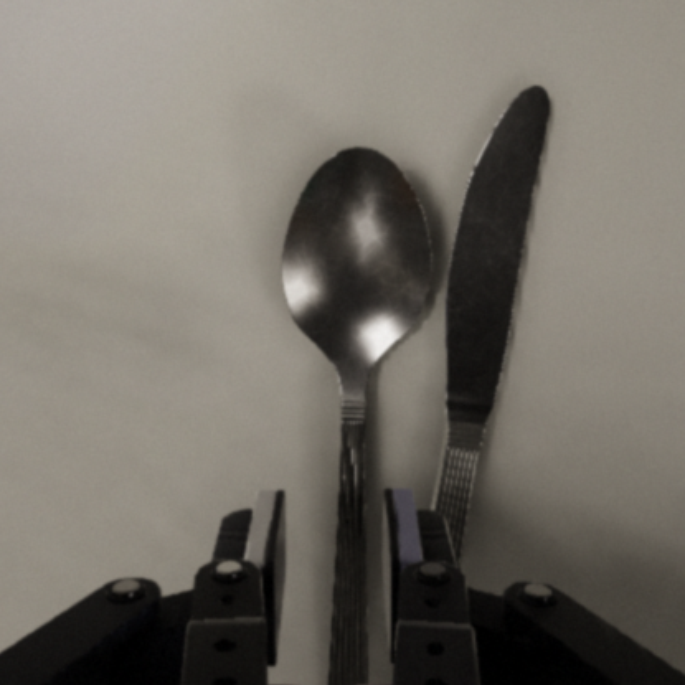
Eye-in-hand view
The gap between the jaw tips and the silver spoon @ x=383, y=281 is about 6.9 cm.
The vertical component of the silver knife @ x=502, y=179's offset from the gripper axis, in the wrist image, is 8.0 cm up.
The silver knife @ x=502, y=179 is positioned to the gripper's right.
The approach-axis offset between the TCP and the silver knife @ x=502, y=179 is 4.2 cm.
